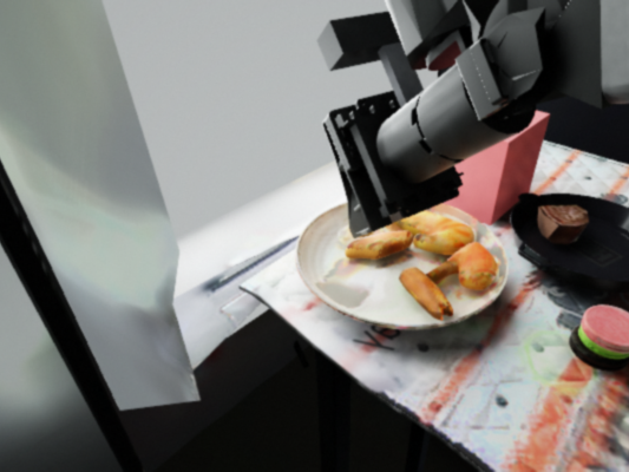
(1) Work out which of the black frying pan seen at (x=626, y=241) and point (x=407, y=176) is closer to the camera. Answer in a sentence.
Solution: Out of the black frying pan seen at (x=626, y=241) and point (x=407, y=176), closest to the camera is point (x=407, y=176).
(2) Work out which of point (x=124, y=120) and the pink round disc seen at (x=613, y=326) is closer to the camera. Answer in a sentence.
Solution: Out of point (x=124, y=120) and the pink round disc seen at (x=613, y=326), closest to the camera is point (x=124, y=120).
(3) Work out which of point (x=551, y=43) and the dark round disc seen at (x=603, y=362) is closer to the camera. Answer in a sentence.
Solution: Out of point (x=551, y=43) and the dark round disc seen at (x=603, y=362), closest to the camera is point (x=551, y=43).
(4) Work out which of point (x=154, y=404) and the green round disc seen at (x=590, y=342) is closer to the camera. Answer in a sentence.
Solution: Out of point (x=154, y=404) and the green round disc seen at (x=590, y=342), closest to the camera is the green round disc seen at (x=590, y=342).
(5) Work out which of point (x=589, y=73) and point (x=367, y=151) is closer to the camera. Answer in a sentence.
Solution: Out of point (x=589, y=73) and point (x=367, y=151), closest to the camera is point (x=589, y=73).
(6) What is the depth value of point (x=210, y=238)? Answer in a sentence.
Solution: Relative to the camera, point (x=210, y=238) sits at a depth of 540 millimeters.
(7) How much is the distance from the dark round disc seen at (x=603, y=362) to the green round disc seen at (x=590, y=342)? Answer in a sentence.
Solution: The vector from the dark round disc seen at (x=603, y=362) to the green round disc seen at (x=590, y=342) has a length of 16 millimeters.
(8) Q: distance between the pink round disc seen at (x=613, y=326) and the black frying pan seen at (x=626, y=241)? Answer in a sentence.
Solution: The vector from the pink round disc seen at (x=613, y=326) to the black frying pan seen at (x=626, y=241) has a length of 161 millimeters.
